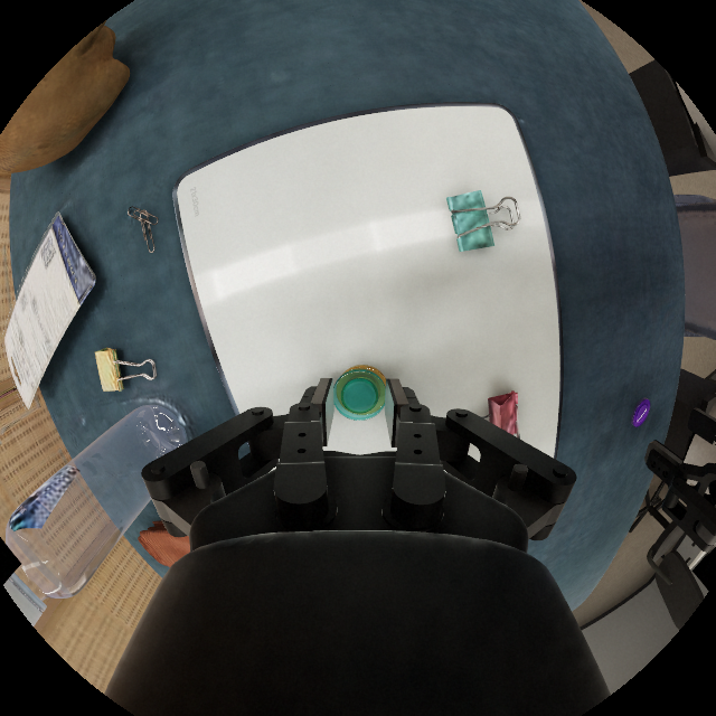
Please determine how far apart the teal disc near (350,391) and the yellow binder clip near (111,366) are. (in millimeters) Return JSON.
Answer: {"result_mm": 182}
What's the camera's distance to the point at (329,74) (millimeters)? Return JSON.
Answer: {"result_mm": 121}
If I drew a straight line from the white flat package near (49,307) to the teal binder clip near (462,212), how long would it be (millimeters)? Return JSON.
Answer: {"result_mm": 315}
